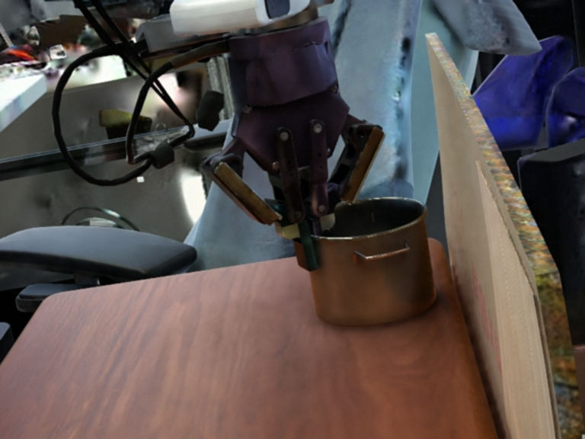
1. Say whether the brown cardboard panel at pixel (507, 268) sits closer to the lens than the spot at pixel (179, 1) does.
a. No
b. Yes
b. Yes
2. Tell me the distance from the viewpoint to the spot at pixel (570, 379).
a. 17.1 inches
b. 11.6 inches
a. 17.1 inches
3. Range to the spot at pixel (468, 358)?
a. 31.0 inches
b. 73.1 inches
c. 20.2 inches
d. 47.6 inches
a. 31.0 inches
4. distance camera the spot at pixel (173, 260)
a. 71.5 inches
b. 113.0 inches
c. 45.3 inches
c. 45.3 inches
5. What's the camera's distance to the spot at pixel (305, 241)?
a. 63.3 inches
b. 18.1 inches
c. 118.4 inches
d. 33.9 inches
d. 33.9 inches
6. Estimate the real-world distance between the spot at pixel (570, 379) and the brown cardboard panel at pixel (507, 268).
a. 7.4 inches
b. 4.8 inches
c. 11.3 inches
b. 4.8 inches
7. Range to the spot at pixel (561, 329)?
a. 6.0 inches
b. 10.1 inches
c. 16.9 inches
c. 16.9 inches
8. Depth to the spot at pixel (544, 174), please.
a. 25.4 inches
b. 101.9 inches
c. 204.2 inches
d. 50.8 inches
b. 101.9 inches
